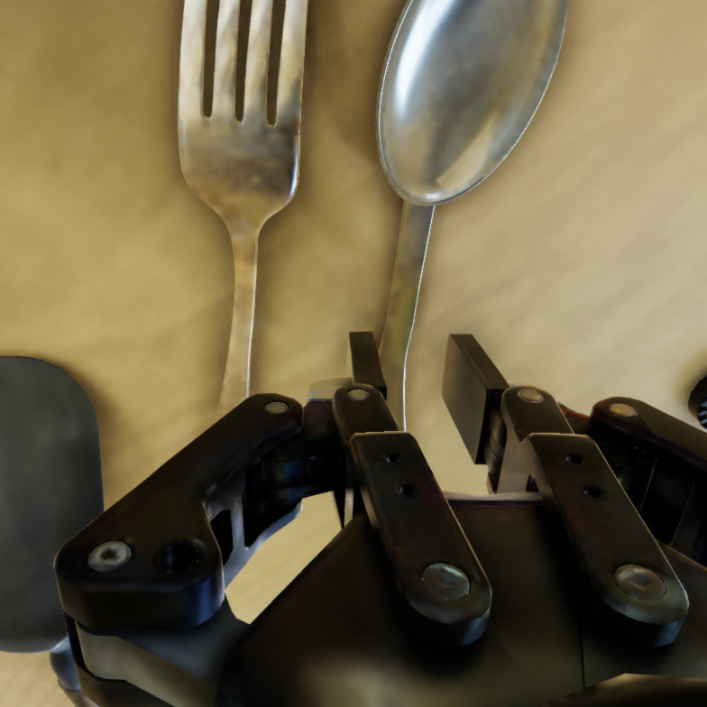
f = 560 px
Query: Okay, how far behind the spoon at column 472, row 31 does the spot at column 338, row 173 sit? Reply in plain English.
Result: 23 mm farther.
Query: From where this photo was taken, how far away is the silver fork at column 258, row 180? Reply in plain English.
Result: I'd estimate 128 mm.
Query: Tell me the distance from the viewpoint to the spot at column 401, row 634. Reply in plain English.
Result: Roughly 72 mm.
Query: Quick one: depth of the spot at column 41, row 572? Reply in plain English.
Result: Its depth is about 193 mm.
Query: Which sits closer to the camera, the spot at column 477, row 368 or the spot at column 182, row 580, in this frame? Reply in plain English.
Result: It's the spot at column 182, row 580.
Query: Which is the more faraway one, the spot at column 383, row 588 or the spot at column 95, row 181? Reply in plain English.
Result: The spot at column 95, row 181.
Query: Estimate the real-world distance between the spoon at column 472, row 31 and the silver fork at column 258, row 180. Reply in plain English.
Result: That's roughly 57 mm.
